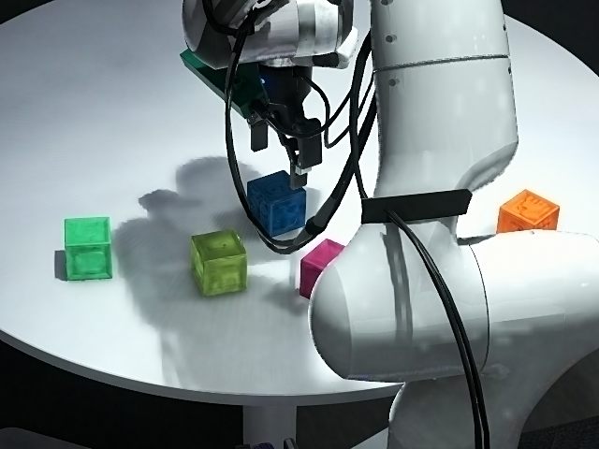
distance the spot at [265, 135] and the olive green block seen at [220, 261]
Give it in meters. No need to be exact.
0.2 meters
Give the depth of the olive green block seen at [220, 261] relative to the camera. Give it in meters. No need to be exact.
1.9 meters
Checking: how far is the spot at [265, 135] from my camera right now? Give it in meters. No need to be exact.
2.0 meters
what is distance of the spot at [145, 250] to the camera
Give it in meters. No need to be exact.
2.0 meters
